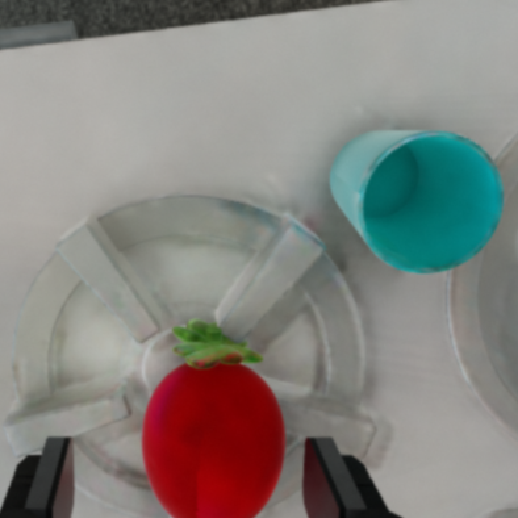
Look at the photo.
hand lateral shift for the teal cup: Right: 8 centimetres.
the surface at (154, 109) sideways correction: Left: 1 centimetre.
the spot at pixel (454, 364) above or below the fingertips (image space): Above.
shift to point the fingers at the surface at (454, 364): Right: 10 centimetres, up: 0 centimetres.
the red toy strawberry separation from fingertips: 1 centimetre.
